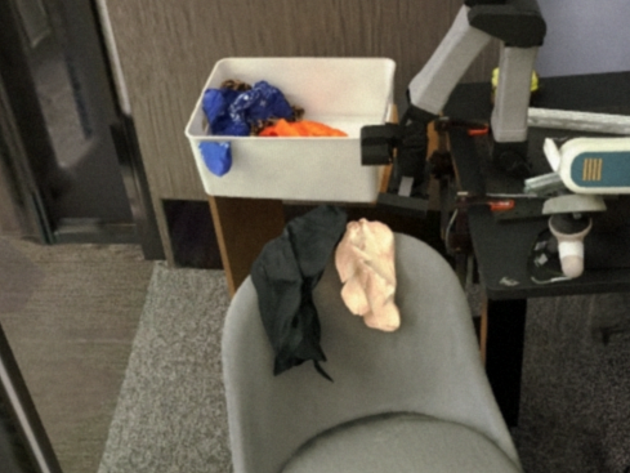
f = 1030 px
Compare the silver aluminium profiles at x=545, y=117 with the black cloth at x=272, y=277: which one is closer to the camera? black cloth
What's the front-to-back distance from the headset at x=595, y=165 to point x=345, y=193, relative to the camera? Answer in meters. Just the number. 0.45
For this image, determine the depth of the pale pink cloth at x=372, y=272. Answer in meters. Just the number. 1.71
